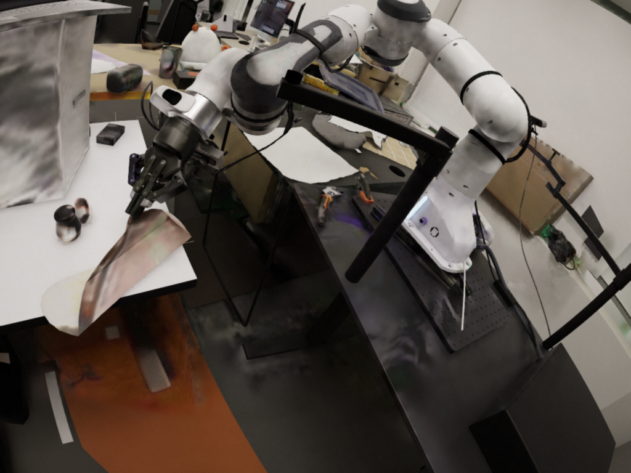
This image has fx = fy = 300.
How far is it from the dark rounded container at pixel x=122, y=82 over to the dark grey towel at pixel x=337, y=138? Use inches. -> 29.3
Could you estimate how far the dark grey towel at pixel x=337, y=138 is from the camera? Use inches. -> 40.2
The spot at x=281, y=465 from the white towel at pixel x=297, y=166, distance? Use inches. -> 39.9
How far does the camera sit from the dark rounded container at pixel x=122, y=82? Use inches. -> 28.1
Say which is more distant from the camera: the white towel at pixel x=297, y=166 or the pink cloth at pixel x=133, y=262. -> white towel
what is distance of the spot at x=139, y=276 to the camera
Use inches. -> 19.5
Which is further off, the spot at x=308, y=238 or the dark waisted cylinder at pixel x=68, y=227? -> spot at x=308, y=238
